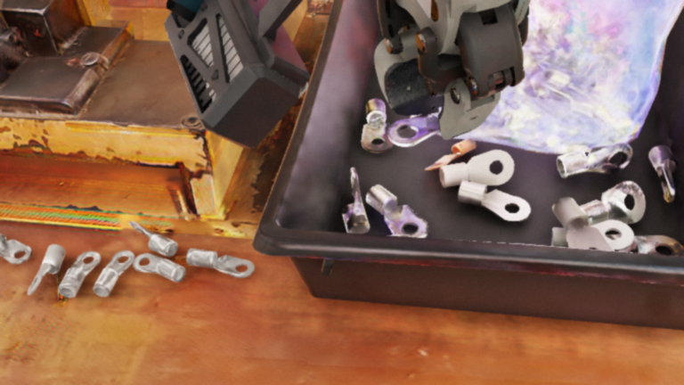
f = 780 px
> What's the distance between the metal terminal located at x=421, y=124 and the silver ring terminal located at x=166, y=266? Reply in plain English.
The vector from the metal terminal located at x=421, y=124 to the silver ring terminal located at x=166, y=266 has a length of 16.3 centimetres.
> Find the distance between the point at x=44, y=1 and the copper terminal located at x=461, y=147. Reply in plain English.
Taking depth into account, the point at x=44, y=1 and the copper terminal located at x=461, y=147 are 26.2 centimetres apart.
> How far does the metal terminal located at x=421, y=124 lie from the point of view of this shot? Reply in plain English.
From the lens, the metal terminal located at x=421, y=124 is about 40.8 centimetres away.
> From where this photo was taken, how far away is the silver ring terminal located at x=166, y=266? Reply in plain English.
The distance from the camera to the silver ring terminal located at x=166, y=266 is 43.6 centimetres.
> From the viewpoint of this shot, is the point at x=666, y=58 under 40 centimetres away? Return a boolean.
False
